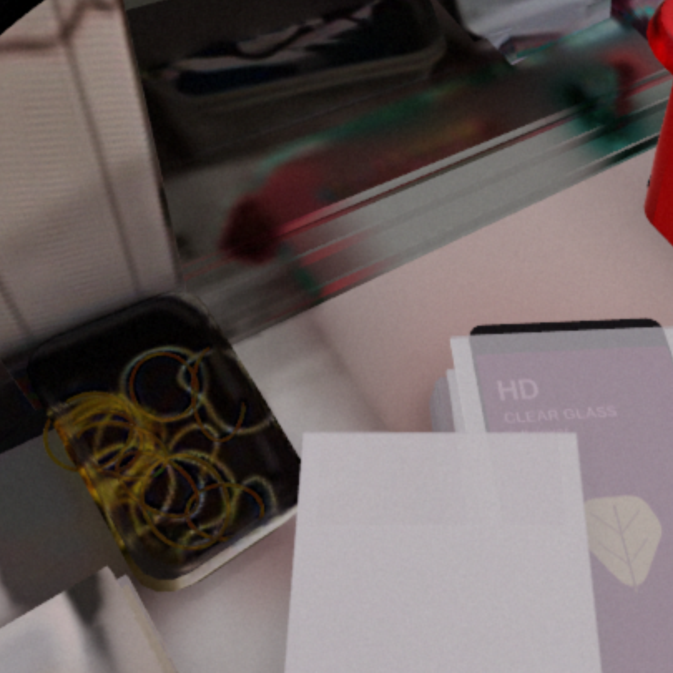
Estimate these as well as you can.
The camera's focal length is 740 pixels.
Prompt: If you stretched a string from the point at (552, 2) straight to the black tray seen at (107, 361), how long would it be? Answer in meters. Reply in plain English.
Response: Straight-line distance, the point at (552, 2) to the black tray seen at (107, 361): 0.304 m.

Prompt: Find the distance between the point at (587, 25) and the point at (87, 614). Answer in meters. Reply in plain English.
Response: Measured in 3D, the distance from the point at (587, 25) to the point at (87, 614) is 0.403 m.

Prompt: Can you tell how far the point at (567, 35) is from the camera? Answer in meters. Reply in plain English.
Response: The point at (567, 35) appears at a camera distance of 0.425 m.

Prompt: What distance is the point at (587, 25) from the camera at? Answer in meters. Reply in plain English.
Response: The scene depth at the point at (587, 25) is 0.431 m.

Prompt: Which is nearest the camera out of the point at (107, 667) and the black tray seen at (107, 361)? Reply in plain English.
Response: For the point at (107, 667) versus the black tray seen at (107, 361), closer to the camera is the point at (107, 667).

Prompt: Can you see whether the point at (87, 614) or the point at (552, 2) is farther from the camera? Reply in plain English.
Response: Between the point at (87, 614) and the point at (552, 2), the one lying at greater depth is the point at (552, 2).

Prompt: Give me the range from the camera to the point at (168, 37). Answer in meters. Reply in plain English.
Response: From the viewpoint of this photo, the point at (168, 37) is 0.371 m away.

